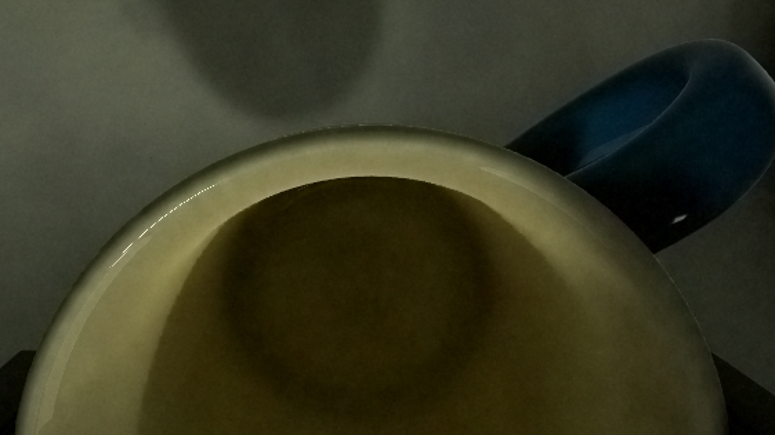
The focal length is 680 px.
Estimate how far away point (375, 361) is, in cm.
11.7
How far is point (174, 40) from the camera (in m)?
0.166
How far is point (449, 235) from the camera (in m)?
0.116
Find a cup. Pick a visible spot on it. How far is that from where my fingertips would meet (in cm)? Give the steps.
Where the fingertips would meet: at (364, 421), depth ≈ 8.0 cm
Cup: at (437, 432), depth ≈ 10.7 cm
Forward = object depth - fingertip depth = 10.7 - 8.0 = 2.7 cm
Right of the fingertips ≈ 1.3 cm
Down from the fingertips ≈ 1.4 cm
Straight-line distance = √(forward² + right² + down²) = √(2.7² + 1.3² + 1.4²) = 3.3 cm
